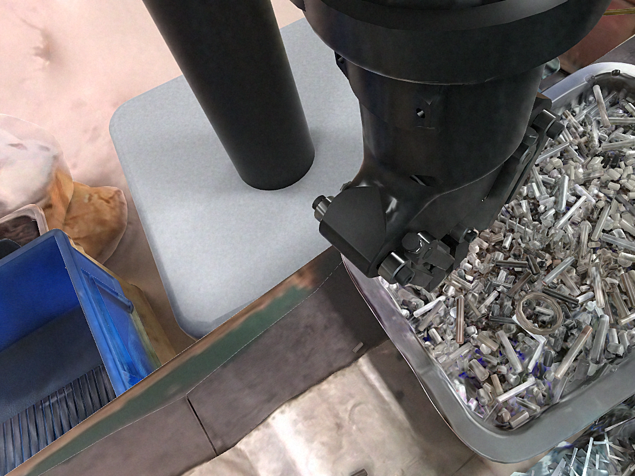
### I'm trying to figure out how much farther back the surface at (282, 111) is than the grey pin seen at (503, 342). Any idea? Measure in centimetres. Just the number.
37.4

### Which is at less depth: the surface at (227, 451) or the surface at (266, 33)?
surface at (227, 451)

### Depth reading at the small ring seen at (557, 310)? Measure in centimetres. Just the number.
27.5

### Need to know if the surface at (493, 204) is further from the camera than the surface at (415, 5). Reply YES or NO.
YES.

### From this vantage point, how far off is the surface at (77, 224)? Measure in centimetres. Just the number.
105.4

